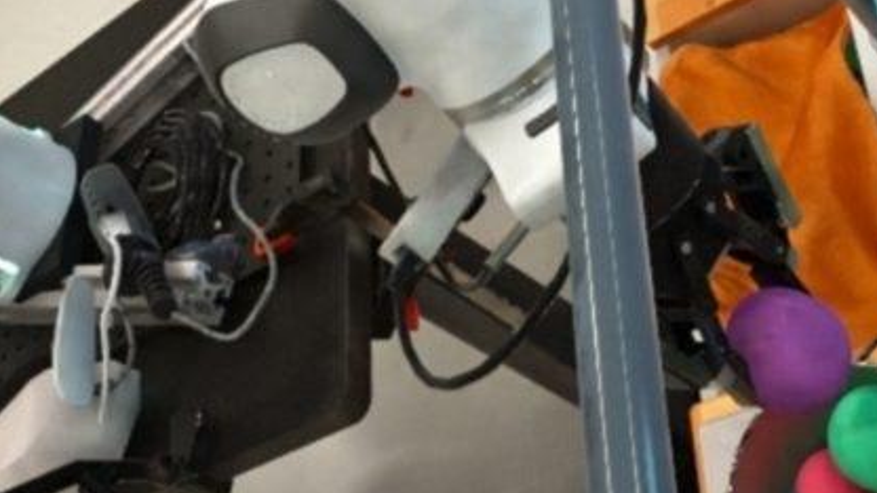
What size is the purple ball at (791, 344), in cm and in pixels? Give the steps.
True size ~ 6.5 cm
Opposite edges: (762, 289), (824, 406)
Size in pixels = sqrt((824 - 762)**2 + (406 - 289)**2) = 132 px
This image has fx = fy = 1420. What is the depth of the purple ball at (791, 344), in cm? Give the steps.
Distance = focal length * true size / size in pixels = 1420 * 6.5 / 132 = 69.9 cm
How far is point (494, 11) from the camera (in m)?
0.59
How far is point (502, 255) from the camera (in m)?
0.63
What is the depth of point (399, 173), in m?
2.25
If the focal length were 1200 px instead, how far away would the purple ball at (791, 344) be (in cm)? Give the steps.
Distance = focal length * true size / size in pixels = 1200 * 6.5 / 132 = 59.1 cm
